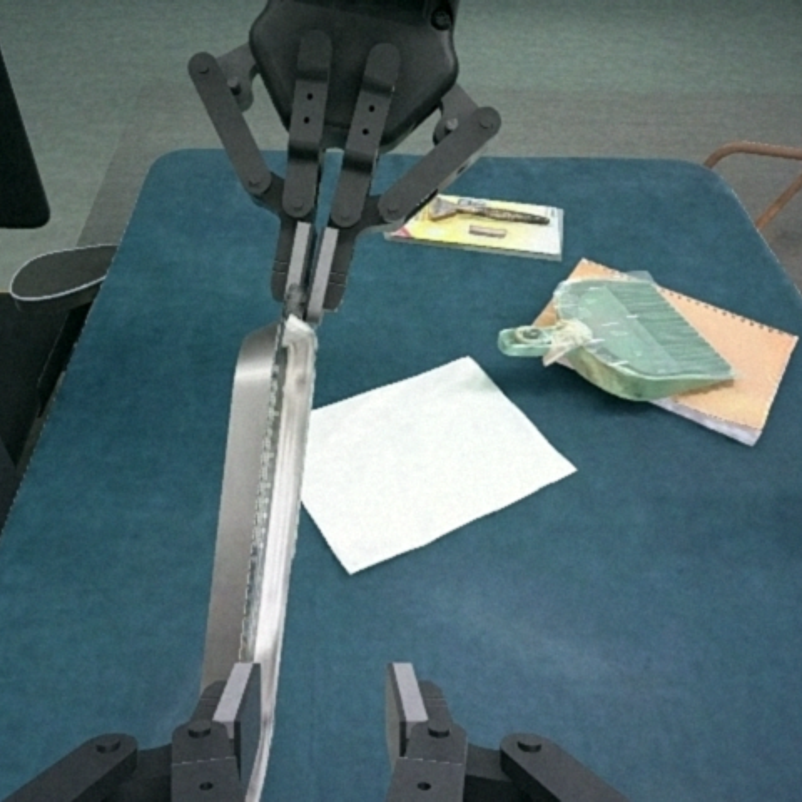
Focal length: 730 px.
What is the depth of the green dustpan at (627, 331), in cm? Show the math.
Actual size ≈ 17.5 cm
Opposite edges: (553, 304), (750, 377)
Apparent size = sqrt((750 - 553)^2 + (377 - 304)^2) = 210 px
Depth = focal length * actual size / apparent size = 730 * 17.5 / 210 = 60.8 cm
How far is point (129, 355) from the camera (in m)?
0.66
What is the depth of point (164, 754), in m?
0.16
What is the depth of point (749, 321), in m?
0.68
